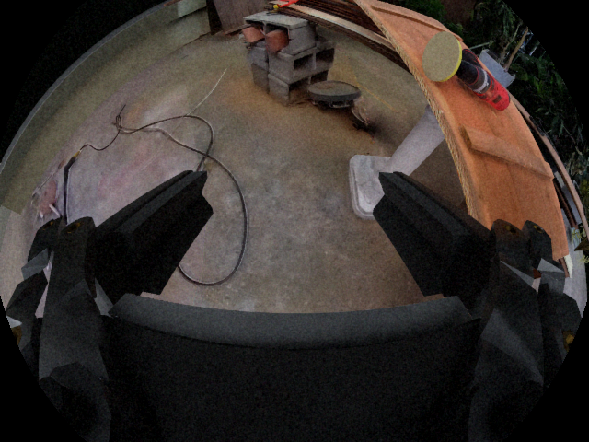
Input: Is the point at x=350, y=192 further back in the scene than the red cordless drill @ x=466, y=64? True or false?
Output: True
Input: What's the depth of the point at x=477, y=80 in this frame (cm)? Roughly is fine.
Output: 20 cm
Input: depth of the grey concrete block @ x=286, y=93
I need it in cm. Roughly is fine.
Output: 105 cm
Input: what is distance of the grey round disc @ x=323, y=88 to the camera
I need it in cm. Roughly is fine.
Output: 98 cm
